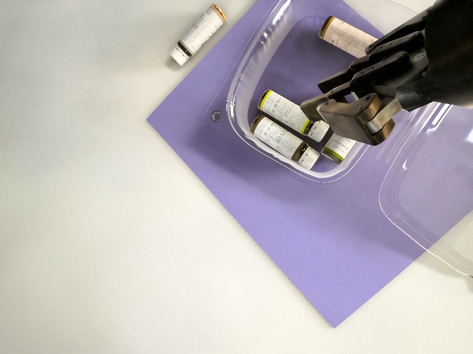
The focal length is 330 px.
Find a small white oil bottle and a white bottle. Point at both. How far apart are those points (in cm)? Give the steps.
Small white oil bottle: pixel (194, 44), depth ≈ 38.7 cm
White bottle: pixel (295, 120), depth ≈ 34.5 cm
Gap in the image plane ≈ 14.8 cm
Depth gap = 38.7 − 34.5 = 4.2 cm
Total distance = √(gap in the image plane² + depth gap²) = √(14.8² + 4.2²) = 15.4 cm
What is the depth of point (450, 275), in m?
0.33
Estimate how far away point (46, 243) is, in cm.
44.4
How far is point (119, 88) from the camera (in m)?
0.43
